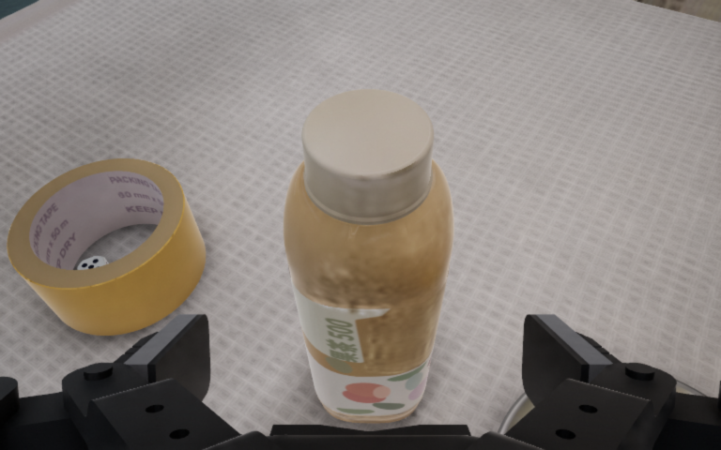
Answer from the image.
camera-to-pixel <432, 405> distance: 0.286 m
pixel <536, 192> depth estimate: 0.382 m
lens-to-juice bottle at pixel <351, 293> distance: 0.176 m
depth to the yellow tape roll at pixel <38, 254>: 0.300 m
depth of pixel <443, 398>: 0.288 m
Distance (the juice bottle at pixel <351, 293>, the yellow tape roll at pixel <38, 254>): 0.218 m
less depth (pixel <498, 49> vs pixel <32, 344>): pixel <32, 344>
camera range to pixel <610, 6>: 0.543 m
